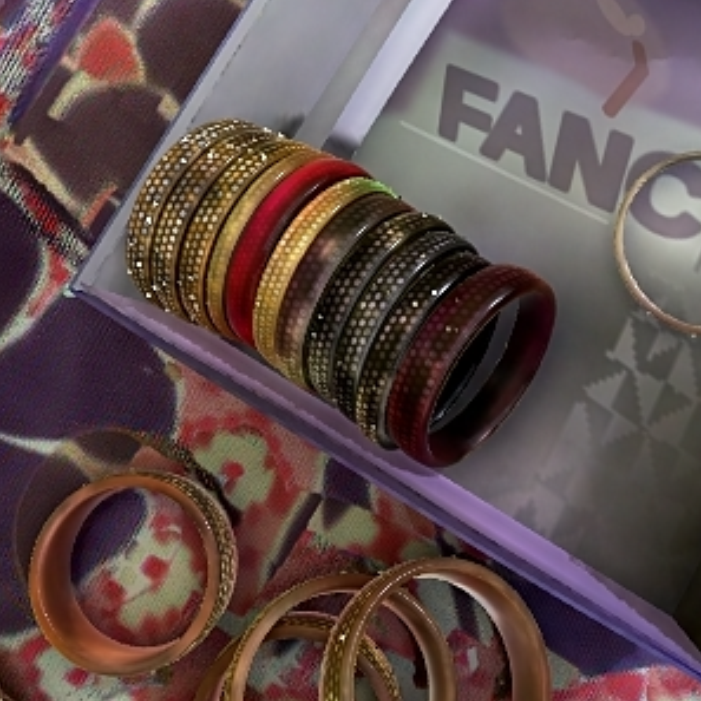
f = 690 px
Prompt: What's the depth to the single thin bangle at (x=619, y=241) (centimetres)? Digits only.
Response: 23.0

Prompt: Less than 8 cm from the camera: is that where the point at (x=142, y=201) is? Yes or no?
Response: no

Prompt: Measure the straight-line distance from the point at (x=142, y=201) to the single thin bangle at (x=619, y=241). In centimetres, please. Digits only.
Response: 15.4

